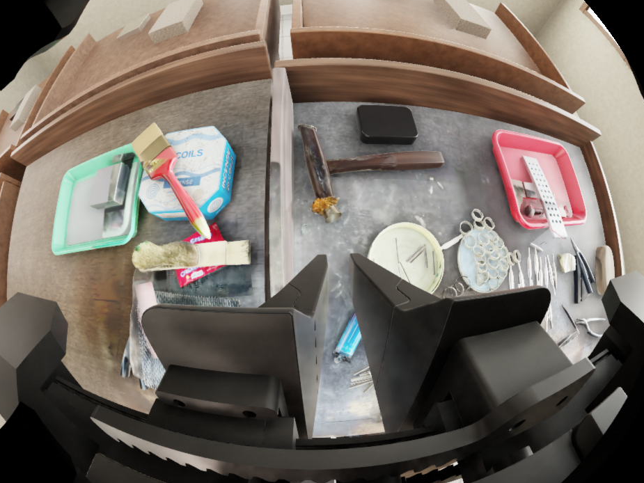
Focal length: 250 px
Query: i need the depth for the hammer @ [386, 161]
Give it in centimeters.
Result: 33.5 cm
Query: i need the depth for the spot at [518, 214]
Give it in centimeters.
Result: 31.5 cm
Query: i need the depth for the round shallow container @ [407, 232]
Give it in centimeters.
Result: 33.6 cm
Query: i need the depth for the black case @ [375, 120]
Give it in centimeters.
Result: 34.7 cm
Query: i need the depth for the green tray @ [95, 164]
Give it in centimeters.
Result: 32.5 cm
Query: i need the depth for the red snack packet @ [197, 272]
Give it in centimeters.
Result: 29.0 cm
